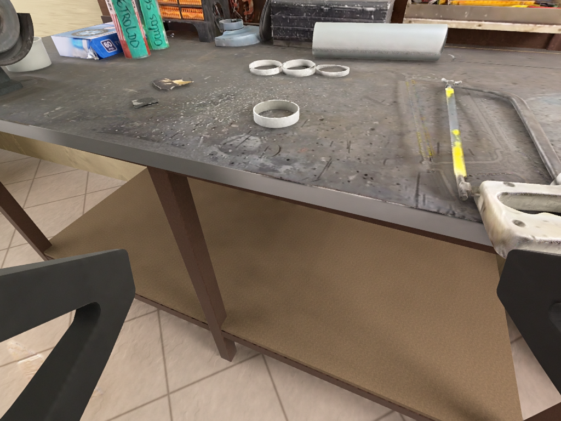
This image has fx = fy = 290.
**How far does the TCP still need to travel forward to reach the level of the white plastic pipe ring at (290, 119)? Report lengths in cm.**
40.6 cm.

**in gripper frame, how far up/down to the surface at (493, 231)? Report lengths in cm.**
7.0 cm down.

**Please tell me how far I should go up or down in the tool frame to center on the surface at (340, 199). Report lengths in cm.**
6.6 cm down.

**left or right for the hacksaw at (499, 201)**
Right.

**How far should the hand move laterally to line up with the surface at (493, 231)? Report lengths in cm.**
18.5 cm to the right.

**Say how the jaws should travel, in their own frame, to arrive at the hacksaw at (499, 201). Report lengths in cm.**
19.7 cm to the right, 4.7 cm down, 19.2 cm forward.

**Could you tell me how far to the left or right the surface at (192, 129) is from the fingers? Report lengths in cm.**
15.0 cm to the left.

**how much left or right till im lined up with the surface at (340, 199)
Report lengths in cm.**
6.0 cm to the right.

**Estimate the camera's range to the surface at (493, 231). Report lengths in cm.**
26.6 cm.

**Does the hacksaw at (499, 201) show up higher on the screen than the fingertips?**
Yes.

